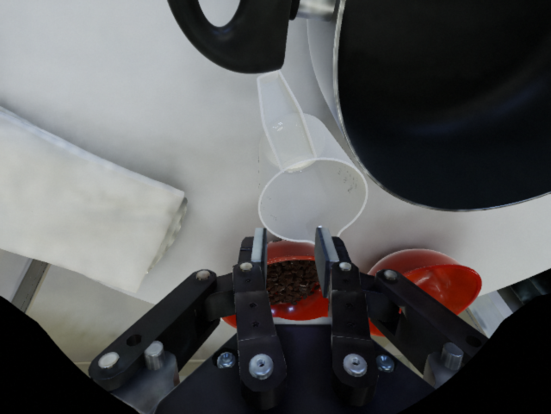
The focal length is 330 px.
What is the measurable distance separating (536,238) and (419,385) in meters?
0.49

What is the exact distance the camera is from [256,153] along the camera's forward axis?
12.00 inches

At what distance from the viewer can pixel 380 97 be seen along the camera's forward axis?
0.922ft

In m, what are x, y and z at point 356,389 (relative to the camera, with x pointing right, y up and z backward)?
(0.021, -0.047, -0.084)

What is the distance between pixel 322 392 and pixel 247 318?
0.03 metres

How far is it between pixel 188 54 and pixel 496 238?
0.45 metres

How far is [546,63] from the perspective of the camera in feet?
0.89

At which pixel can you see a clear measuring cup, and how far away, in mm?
(288, 205), 292 mm

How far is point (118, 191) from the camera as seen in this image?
0.28 m

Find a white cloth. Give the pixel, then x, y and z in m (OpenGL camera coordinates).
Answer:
(121,238), at (-0.149, -0.031, -0.317)

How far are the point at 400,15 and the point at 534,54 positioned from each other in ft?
0.42

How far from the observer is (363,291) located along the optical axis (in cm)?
13.8

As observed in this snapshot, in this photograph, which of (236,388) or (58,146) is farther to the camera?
(58,146)

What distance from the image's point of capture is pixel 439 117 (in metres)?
0.30

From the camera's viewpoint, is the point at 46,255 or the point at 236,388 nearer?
the point at 236,388

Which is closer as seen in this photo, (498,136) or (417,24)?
(417,24)

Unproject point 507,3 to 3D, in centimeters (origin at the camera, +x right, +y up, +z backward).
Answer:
(17.3, 15.2, -24.3)

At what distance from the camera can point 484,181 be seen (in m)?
0.26

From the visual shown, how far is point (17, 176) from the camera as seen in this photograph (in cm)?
26.6
